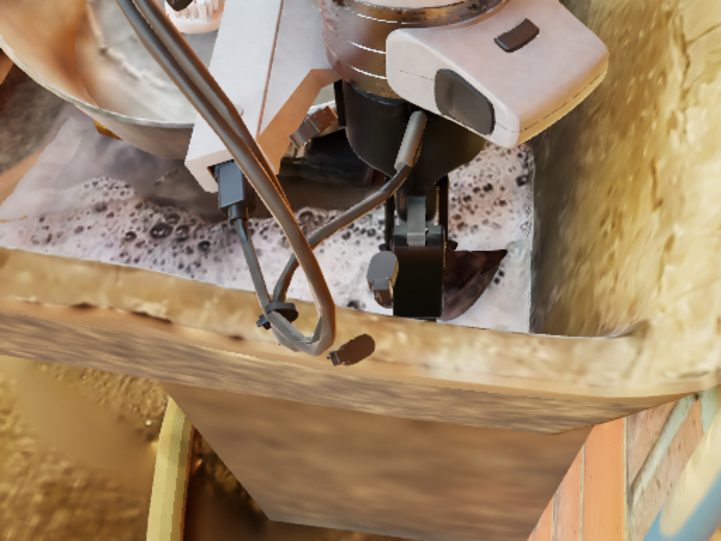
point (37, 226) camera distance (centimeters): 58.0
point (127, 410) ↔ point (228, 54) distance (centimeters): 106.0
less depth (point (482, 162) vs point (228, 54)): point (228, 54)
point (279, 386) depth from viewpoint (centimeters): 47.2
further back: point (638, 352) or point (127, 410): point (127, 410)
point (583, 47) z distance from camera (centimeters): 32.9
